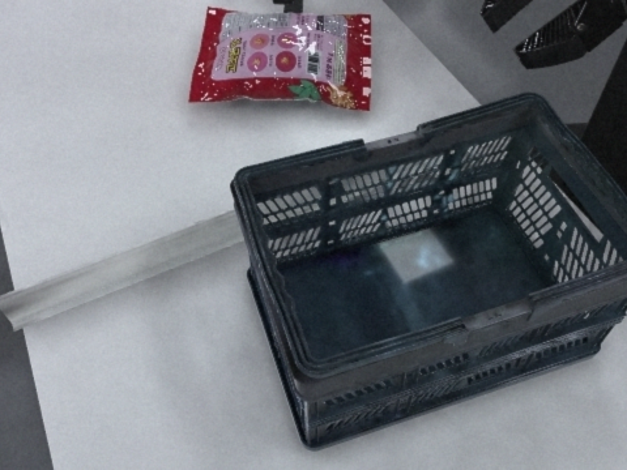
The photo places the red snack bag at pixel x=293, y=56 at a depth of 77.5 centimetres.
The white strip at pixel x=77, y=293 sits 63.1 centimetres from the camera.
From where the picture was taken, the point at x=324, y=328 is about 61.1 centimetres away.
Between the point at x=318, y=86 and the point at x=491, y=407, the nearer to the camera turns out to be the point at x=491, y=407.
